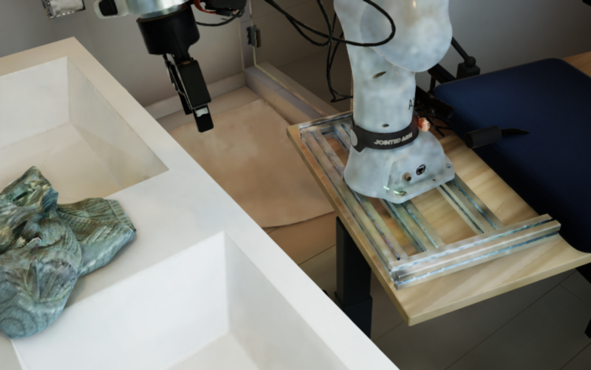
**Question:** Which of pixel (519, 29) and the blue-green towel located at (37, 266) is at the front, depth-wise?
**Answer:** the blue-green towel located at (37, 266)

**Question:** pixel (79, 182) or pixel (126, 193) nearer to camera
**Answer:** pixel (126, 193)

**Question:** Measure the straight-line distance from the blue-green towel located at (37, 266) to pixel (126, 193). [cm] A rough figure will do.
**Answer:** 24 centimeters

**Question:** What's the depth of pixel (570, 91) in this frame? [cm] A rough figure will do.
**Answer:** 134 centimeters

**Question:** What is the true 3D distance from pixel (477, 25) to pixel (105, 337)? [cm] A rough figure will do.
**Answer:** 164 centimeters

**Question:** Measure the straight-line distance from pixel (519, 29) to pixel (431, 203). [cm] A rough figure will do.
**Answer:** 127 centimeters

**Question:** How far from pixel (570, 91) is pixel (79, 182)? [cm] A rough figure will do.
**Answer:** 111 centimeters

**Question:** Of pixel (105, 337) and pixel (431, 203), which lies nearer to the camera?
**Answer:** pixel (105, 337)

